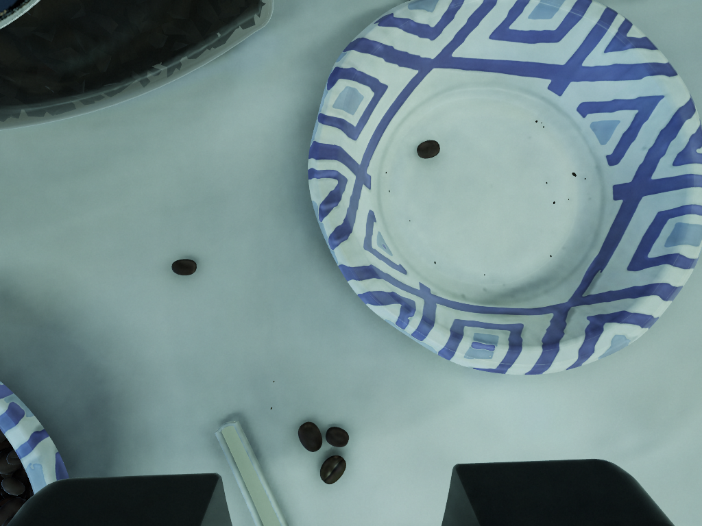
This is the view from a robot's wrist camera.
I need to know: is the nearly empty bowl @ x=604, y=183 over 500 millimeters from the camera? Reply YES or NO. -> NO
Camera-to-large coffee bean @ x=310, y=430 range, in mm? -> That's 183 millimeters.
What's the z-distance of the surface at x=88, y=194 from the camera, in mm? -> Depth: 194 millimeters.
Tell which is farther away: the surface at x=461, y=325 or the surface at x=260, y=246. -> The surface at x=260, y=246.
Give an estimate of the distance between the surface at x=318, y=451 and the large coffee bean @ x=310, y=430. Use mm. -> About 11 millimeters, straight-line.
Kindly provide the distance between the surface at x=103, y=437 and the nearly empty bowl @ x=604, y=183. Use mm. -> approx 237 millimeters
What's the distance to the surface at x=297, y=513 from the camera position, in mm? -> Estimated at 183 millimeters.
